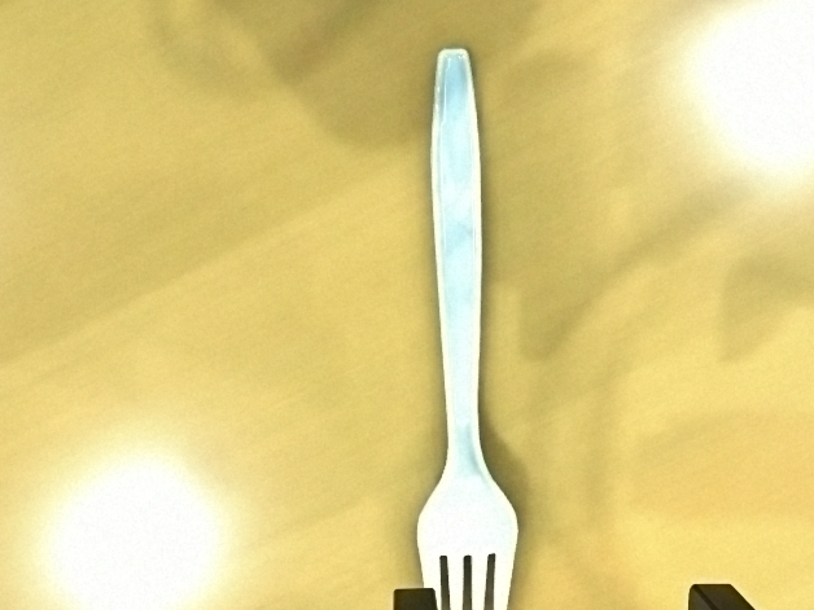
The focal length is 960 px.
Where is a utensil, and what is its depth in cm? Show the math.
Pixel: (476, 509)
Opposite edges: (467, 52), (467, 555)
Span in pixels = 555 - 52 = 503 px
True span ~ 12.5 cm
Depth = focal length * true span / span in pixels = 960 * 12.5 / 503 = 23.9 cm
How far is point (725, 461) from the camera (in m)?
0.258
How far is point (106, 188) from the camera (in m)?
0.241
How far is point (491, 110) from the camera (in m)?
0.239
